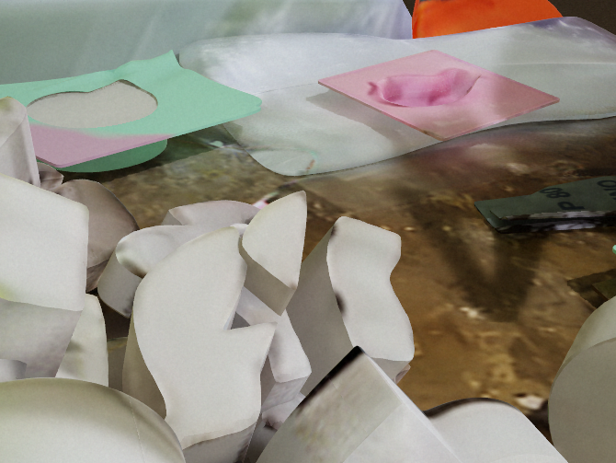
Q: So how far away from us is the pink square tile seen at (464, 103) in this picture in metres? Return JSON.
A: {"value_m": 0.486}
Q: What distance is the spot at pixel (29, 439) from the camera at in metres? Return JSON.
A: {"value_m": 0.157}
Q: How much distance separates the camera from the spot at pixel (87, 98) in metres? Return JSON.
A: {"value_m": 0.475}
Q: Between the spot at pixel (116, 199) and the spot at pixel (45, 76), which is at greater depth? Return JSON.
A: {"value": "spot at pixel (45, 76)"}
